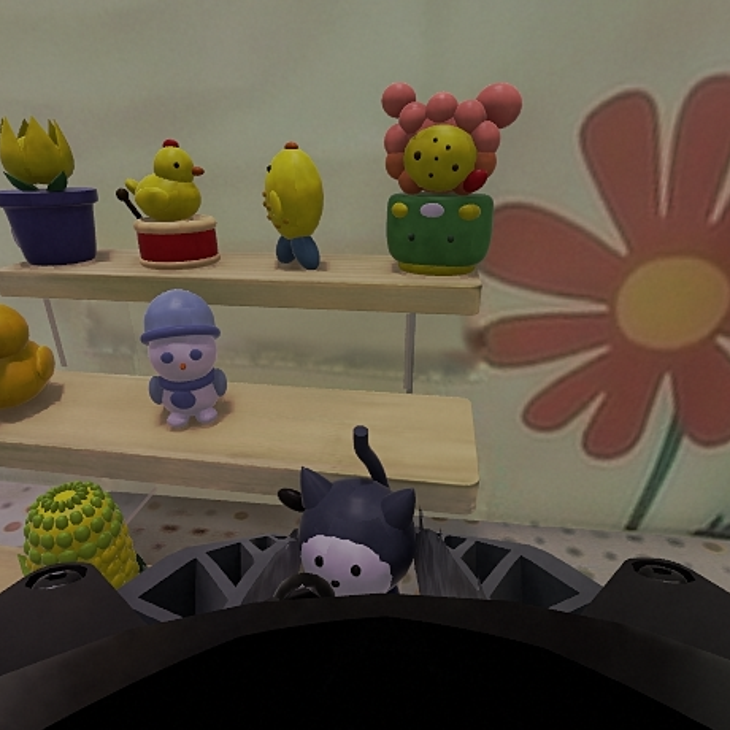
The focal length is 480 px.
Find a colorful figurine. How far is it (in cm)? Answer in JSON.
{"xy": [429, 224], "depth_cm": 17.6}
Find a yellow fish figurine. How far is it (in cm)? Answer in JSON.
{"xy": [286, 172], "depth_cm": 18.1}
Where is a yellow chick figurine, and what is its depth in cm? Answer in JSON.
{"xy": [181, 243], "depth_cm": 19.4}
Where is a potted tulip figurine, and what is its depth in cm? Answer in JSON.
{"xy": [35, 215], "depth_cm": 19.7}
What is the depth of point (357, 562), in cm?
9.7
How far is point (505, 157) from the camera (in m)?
0.20
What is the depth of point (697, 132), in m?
0.18
